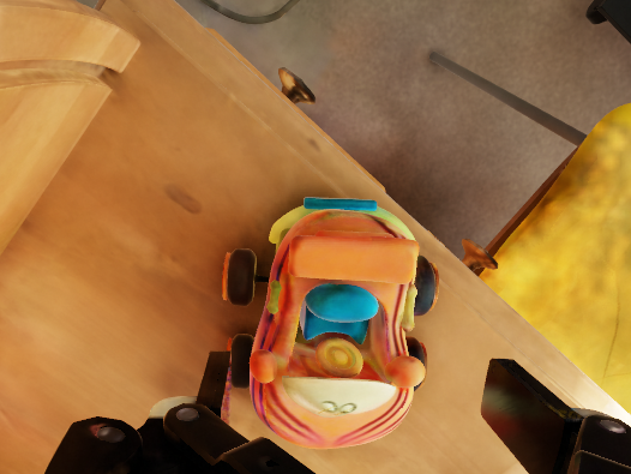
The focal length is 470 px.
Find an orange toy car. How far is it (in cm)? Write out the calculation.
Position in the image: (329, 351)
Edge pixels: (330, 198), (330, 448)
Span in the image = 448 - 198 = 250 px
Real span: about 11.5 cm
Depth = focal length * real span / span in the image = 470 * 11.5 / 250 = 21.6 cm
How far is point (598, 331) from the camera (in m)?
0.486
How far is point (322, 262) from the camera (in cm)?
18.2
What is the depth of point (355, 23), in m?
0.850
